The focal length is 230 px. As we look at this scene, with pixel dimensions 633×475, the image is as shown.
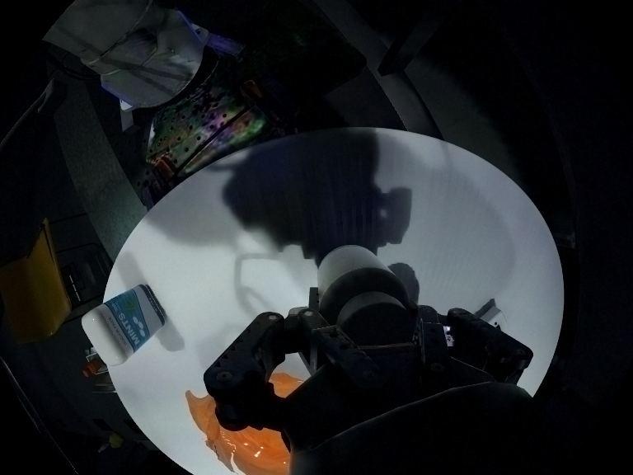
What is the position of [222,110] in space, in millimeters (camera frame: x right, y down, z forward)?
(-139, -188, 293)

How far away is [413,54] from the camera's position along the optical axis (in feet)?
3.064

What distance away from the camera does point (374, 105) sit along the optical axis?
46.21 inches

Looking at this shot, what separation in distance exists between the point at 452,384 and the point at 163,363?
1.109 feet

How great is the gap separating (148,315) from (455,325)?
282 mm

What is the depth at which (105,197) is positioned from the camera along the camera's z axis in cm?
30.5

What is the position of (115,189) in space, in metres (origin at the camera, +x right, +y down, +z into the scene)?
(-0.362, -0.087, 0.305)

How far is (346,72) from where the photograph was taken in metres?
0.307

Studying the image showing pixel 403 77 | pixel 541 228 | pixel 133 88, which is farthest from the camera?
pixel 403 77

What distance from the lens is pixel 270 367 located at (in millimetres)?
101

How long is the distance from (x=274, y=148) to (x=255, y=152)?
19 millimetres

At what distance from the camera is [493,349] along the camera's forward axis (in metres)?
0.075

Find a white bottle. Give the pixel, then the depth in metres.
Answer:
(344, 267), 0.138 metres

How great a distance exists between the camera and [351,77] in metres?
0.325

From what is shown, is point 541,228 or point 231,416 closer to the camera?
point 231,416

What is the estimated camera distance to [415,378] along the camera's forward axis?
0.227 ft

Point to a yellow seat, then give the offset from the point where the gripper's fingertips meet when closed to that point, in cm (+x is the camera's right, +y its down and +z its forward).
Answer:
(63,302), offset (-102.8, 21.0, 33.5)

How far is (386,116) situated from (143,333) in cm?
141.0

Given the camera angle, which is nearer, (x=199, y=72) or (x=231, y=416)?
(x=231, y=416)
